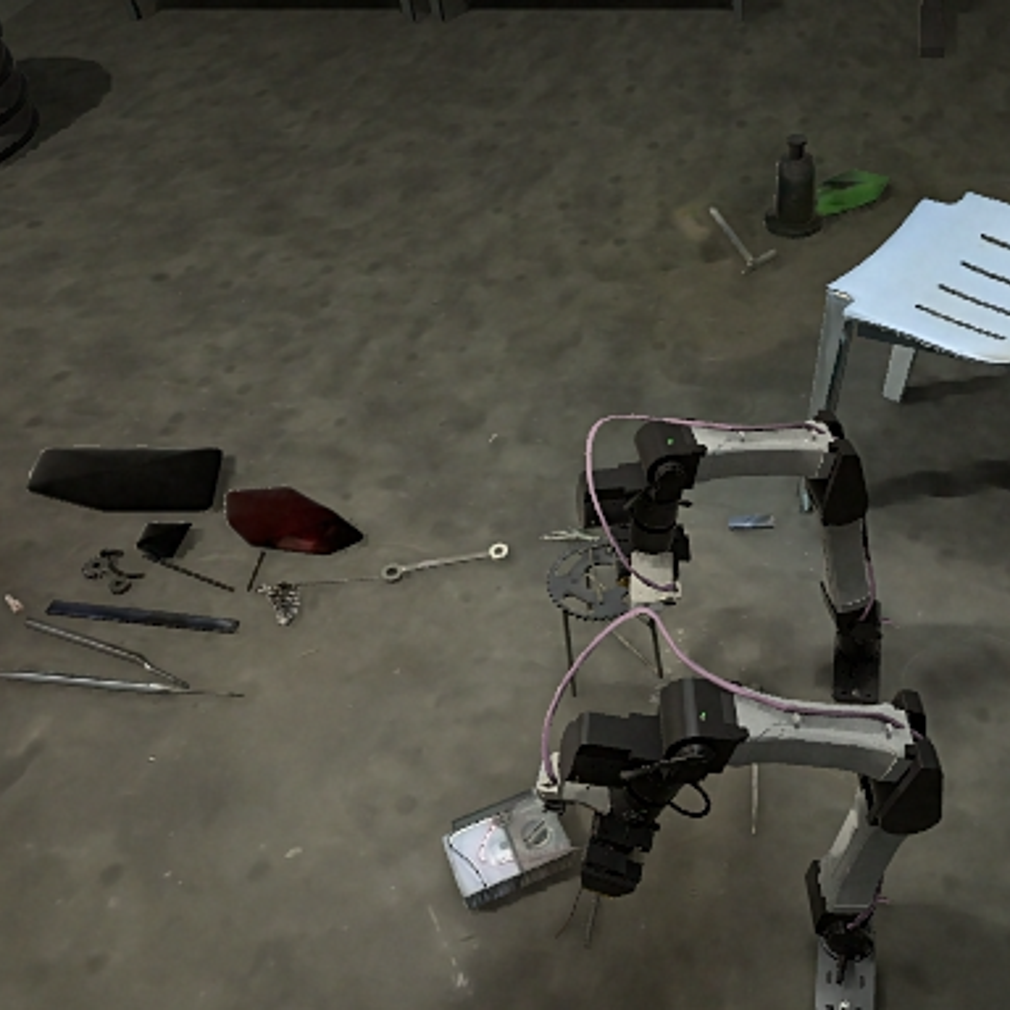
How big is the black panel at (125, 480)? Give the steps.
Physical span ≈ 36.8 cm
Edges: (28, 480), (217, 480)
Span in pixels = 217 − 28 = 189 px
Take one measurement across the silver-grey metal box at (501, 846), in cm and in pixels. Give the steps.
Physical span ≈ 15.2 cm
Edges: (452, 868), (560, 822)
Span in pixels = √((560 − 452)² + (868 − 822)²) = 117 px
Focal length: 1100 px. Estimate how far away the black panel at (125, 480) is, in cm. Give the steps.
Depth = focal length × physical span / span in pixels = 1100 × 36.8 / 189 = 214.2 cm
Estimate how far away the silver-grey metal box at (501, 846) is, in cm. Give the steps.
Depth = focal length × physical span / span in pixels = 1100 × 15.2 / 117 = 142.9 cm
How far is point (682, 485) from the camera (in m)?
1.31
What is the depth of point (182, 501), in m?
2.00
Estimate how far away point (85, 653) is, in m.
1.79
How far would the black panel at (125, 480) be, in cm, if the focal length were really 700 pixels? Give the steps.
Depth = focal length × physical span / span in pixels = 700 × 36.8 / 189 = 136.3 cm
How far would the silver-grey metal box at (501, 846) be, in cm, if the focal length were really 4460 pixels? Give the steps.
Depth = focal length × physical span / span in pixels = 4460 × 15.2 / 117 = 579.4 cm
